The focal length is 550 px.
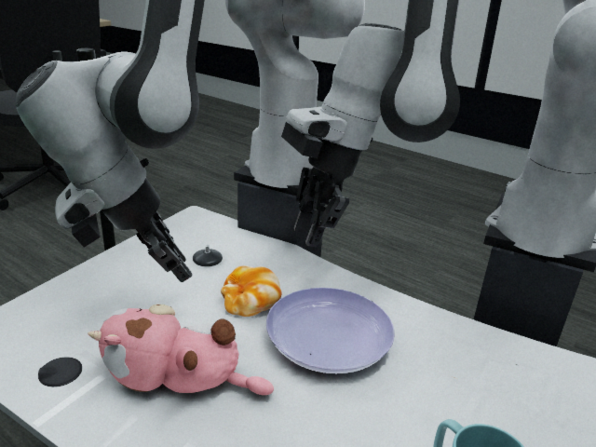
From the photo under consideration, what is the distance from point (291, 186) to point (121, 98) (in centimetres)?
51.0

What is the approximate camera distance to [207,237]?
1.115 metres

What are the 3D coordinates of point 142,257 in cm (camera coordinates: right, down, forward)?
(-29.8, 6.5, 103.2)

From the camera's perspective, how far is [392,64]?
780 mm

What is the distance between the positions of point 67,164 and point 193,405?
0.351m

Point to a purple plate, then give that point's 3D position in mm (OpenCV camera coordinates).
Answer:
(343, 339), at (70, 180, 848)

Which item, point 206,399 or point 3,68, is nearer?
point 206,399

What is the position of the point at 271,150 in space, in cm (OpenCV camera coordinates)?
(-5.2, -14.2, 105.6)

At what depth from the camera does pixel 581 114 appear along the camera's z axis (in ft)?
2.596

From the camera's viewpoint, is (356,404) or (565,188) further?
(565,188)

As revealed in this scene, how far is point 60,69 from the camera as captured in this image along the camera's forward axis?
2.066ft

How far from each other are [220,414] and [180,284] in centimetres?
30.9

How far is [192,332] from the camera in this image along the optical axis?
723mm

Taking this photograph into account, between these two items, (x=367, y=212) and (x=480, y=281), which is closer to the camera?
(x=480, y=281)

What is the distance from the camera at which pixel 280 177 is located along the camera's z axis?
3.500 ft

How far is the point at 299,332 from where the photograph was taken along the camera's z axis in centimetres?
85.6

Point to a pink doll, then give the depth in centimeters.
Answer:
[135, 333], 69.2 centimeters

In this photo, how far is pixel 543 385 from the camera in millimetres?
794

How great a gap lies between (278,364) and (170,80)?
1.408ft
